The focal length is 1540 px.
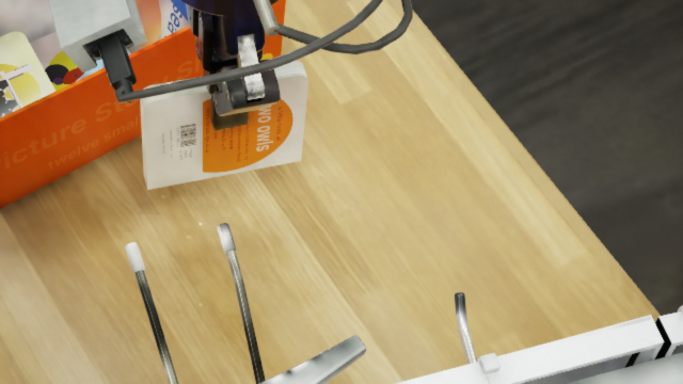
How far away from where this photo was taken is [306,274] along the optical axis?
1.001 m

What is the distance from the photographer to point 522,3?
211.8 cm

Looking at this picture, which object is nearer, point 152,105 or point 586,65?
point 152,105

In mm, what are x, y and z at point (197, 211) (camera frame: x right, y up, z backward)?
(-95, -13, -1019)

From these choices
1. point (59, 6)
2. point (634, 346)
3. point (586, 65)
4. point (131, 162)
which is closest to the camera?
point (634, 346)

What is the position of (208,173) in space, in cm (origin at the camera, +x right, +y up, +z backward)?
(-8.4, 1.2, -97.1)

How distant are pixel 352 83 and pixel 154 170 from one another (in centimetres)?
19.5

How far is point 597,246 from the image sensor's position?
40.67 inches

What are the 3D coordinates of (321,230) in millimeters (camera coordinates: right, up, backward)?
(-13, -26, -1020)

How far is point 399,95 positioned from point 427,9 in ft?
3.377

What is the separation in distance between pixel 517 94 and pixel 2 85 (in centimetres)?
112.1

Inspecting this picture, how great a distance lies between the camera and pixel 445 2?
6.910ft

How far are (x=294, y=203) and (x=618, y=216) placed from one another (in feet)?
3.243

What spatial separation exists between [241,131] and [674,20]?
130.7cm

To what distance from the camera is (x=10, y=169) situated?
0.977m

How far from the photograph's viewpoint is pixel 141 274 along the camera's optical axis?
0.612m

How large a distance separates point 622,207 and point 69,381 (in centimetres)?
113.7

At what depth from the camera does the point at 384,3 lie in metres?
1.131

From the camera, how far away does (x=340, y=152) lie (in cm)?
105.6

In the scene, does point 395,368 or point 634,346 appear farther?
point 395,368

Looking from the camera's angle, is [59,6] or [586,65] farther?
[586,65]

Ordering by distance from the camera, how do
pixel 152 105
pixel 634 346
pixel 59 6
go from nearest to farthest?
pixel 634 346
pixel 59 6
pixel 152 105

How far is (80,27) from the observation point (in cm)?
72.7
